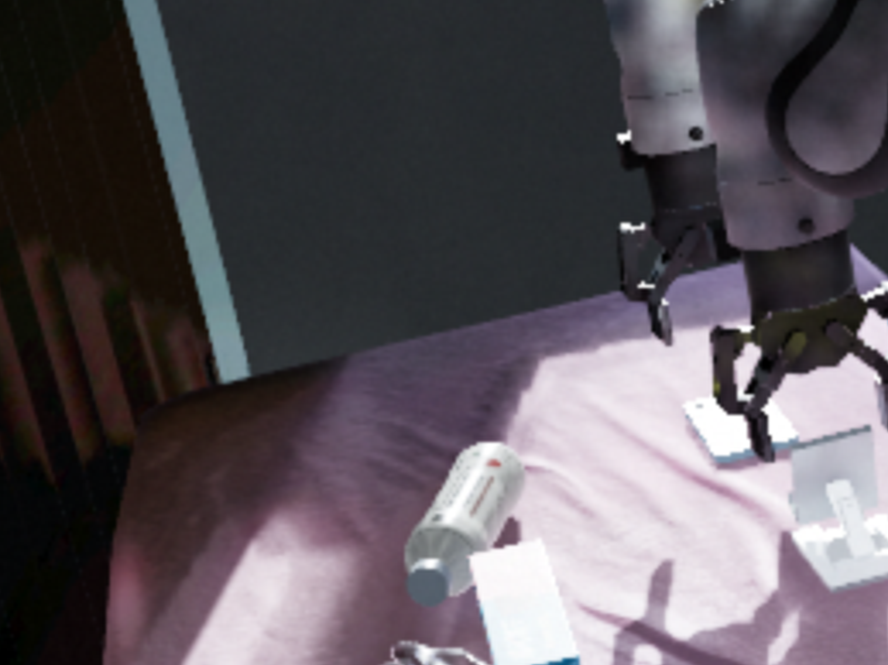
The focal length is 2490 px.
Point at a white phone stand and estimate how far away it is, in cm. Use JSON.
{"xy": [876, 546], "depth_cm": 180.3}
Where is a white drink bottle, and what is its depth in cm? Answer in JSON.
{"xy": [461, 536], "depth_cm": 189.1}
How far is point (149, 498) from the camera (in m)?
2.290
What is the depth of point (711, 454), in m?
2.058
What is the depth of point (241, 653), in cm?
191.3
